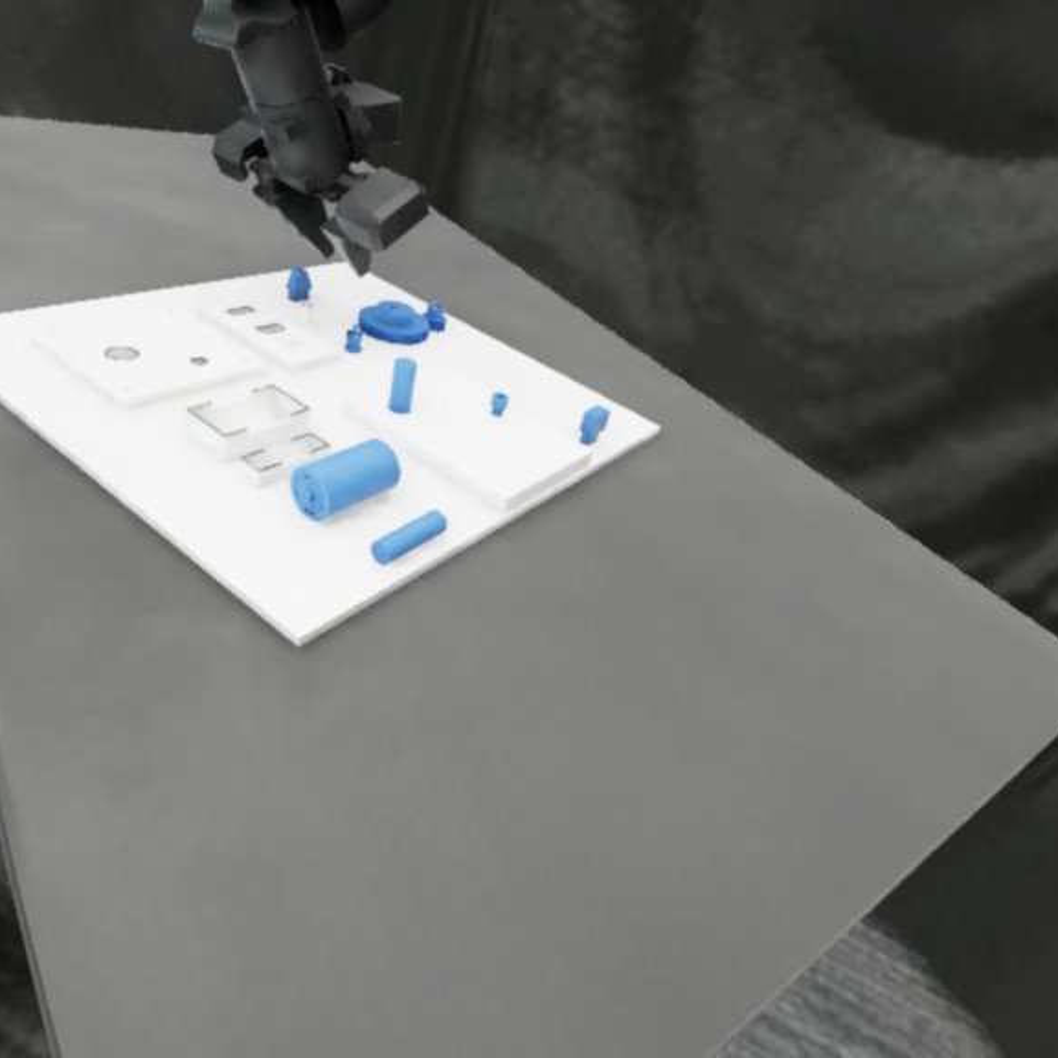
**Question:** Need depth of the large blue gear at pixel (x=392, y=329) from the camera. [cm] A rough figure will do. Reply in plain English.
**Answer:** Depth: 67 centimetres.

**Question:** Need depth of the thick blue cylinder at pixel (x=322, y=487) from the camera. [cm] A rough figure will do. Reply in plain English.
**Answer:** Depth: 44 centimetres.

**Question:** Need depth of the thin blue cylinder at pixel (x=399, y=544) from the camera. [cm] A rough figure will do. Reply in plain English.
**Answer:** Depth: 44 centimetres.

